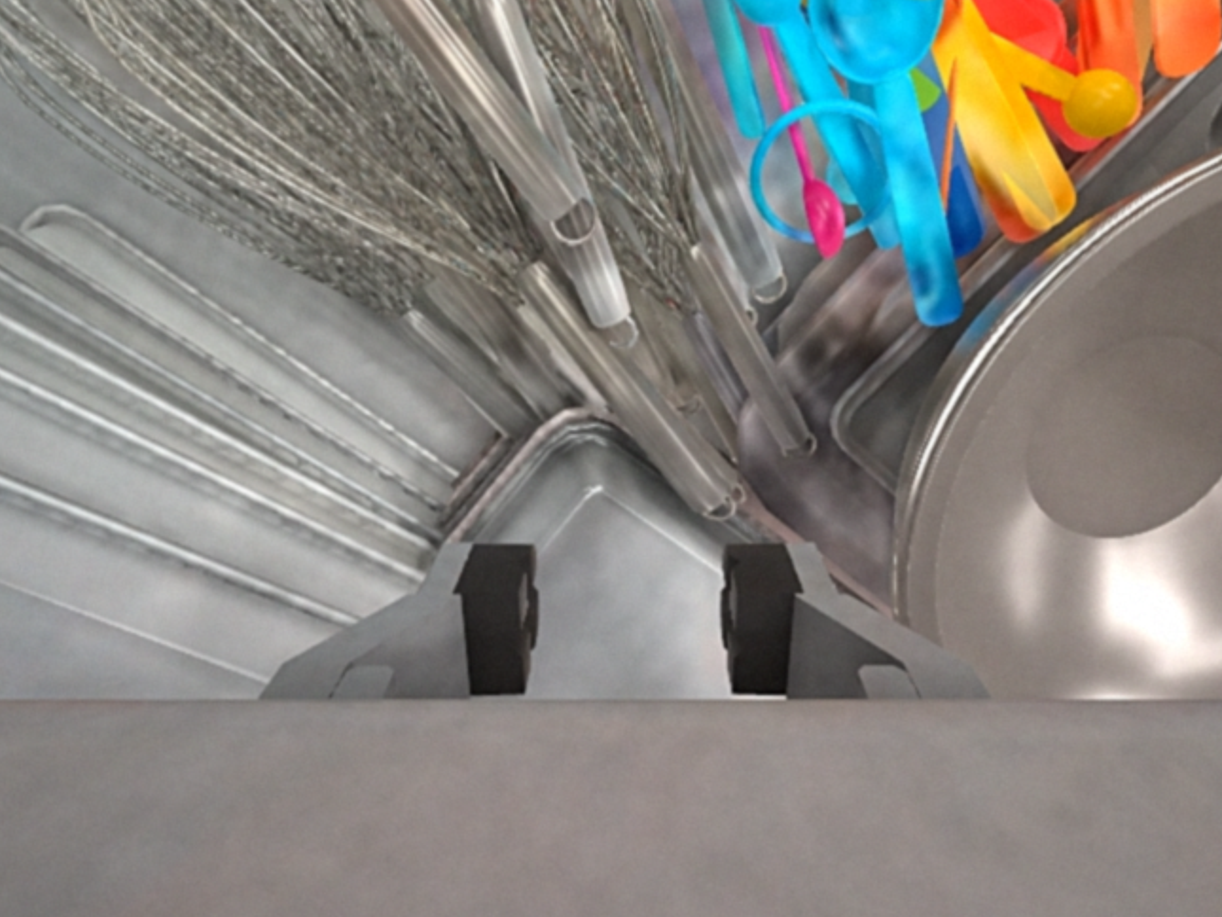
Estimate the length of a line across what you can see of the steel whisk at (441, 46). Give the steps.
Actual size ~ 1.5 cm
Edge pixels: (418, 64), (465, 28)
Size in the image = sqrt((465 - 418)**2 + (64 - 28)**2) = 59 px
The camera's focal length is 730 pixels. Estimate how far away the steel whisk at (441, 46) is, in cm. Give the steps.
Depth = focal length * actual size / size in the image = 730 * 1.5 / 59 = 18.6 cm
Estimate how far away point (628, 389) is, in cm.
25.6
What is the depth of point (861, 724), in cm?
6.6
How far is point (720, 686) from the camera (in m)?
0.303
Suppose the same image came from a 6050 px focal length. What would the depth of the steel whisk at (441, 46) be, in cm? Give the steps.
Depth = focal length * actual size / size in the image = 6050 * 1.5 / 59 = 153.8 cm
